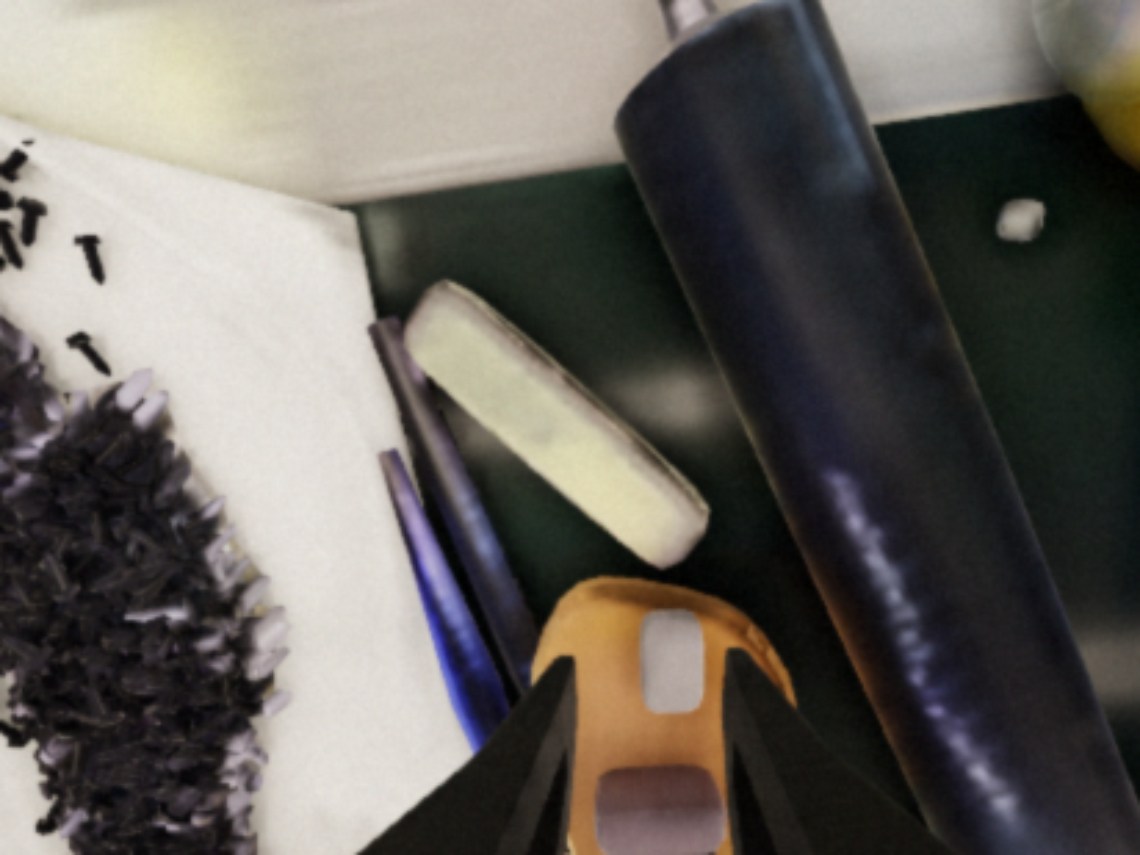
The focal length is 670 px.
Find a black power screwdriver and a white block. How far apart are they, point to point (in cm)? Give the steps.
Black power screwdriver: pixel (831, 419), depth ≈ 10.2 cm
White block: pixel (665, 524), depth ≈ 13.6 cm
Gap across the image ≈ 2.9 cm
Depth gap = 13.6 - 10.2 = 3.4 cm
Total distance = √(gap across the image² + depth gap²) = √(2.9² + 3.4²) = 4.5 cm
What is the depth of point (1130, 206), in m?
0.129
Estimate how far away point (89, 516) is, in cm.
13.4
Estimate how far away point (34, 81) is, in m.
0.131
